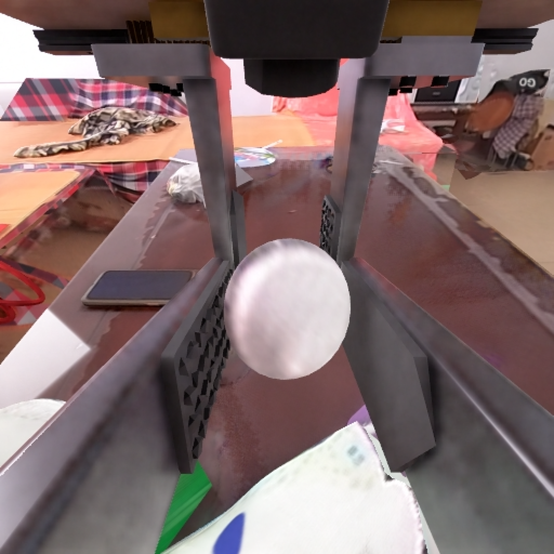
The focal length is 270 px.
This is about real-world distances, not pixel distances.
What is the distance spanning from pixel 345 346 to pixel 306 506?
16.2 cm

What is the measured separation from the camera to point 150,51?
63 millimetres

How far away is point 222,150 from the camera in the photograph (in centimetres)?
8.0

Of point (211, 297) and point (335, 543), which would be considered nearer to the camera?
point (211, 297)

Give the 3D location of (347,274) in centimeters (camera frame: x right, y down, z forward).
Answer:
(2.0, -0.1, 7.7)

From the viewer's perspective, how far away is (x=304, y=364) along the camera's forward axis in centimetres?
5.7

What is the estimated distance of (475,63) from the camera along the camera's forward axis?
0.064 metres

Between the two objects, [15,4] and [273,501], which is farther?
[273,501]

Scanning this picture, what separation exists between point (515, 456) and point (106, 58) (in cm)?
9.9

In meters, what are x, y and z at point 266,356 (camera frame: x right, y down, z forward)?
(-0.002, 0.017, 0.057)

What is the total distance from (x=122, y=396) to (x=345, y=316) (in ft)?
0.139

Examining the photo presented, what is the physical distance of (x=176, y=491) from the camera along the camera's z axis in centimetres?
17.9

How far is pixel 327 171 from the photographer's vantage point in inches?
30.40

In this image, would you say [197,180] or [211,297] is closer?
[211,297]

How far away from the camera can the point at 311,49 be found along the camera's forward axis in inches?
1.48

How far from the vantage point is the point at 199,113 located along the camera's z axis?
7.4 cm

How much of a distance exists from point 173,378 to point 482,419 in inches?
1.53
